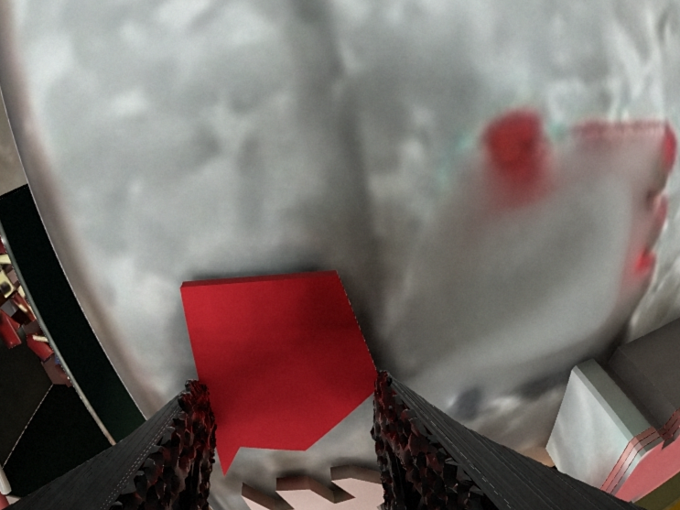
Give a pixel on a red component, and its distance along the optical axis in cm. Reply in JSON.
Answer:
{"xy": [316, 365], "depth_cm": 8.7}

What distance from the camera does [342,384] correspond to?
9.1 centimetres

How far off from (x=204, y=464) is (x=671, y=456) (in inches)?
5.98

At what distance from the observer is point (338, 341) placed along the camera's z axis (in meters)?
0.085

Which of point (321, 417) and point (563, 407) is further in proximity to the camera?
point (563, 407)

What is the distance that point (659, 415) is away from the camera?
0.086 m

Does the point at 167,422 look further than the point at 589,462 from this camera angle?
No

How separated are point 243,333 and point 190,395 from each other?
1.8 centimetres

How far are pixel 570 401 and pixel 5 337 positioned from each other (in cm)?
50.2

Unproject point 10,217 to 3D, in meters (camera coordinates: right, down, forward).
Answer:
(-0.177, -0.024, 0.148)

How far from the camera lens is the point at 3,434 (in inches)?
11.13

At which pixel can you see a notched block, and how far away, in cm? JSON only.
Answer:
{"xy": [659, 379], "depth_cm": 9.3}

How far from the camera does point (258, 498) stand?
0.113 m

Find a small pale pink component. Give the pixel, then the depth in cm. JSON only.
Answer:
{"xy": [362, 501], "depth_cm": 11.7}

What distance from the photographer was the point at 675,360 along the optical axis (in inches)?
3.84

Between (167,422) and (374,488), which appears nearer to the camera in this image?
(167,422)

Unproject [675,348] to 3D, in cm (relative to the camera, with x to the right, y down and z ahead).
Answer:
(13.1, 3.2, 10.2)

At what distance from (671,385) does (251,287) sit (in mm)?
139

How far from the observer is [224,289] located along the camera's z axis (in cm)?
7.6

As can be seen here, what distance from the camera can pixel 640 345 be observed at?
11.0 cm
